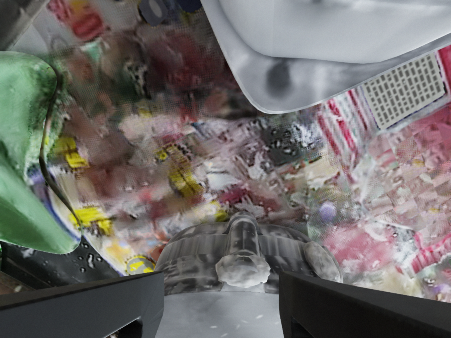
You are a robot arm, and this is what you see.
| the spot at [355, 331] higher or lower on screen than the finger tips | Lower. |
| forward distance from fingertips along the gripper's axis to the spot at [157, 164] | 0.065 m. |
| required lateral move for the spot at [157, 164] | Left. |
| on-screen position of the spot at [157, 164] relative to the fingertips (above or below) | Above. |
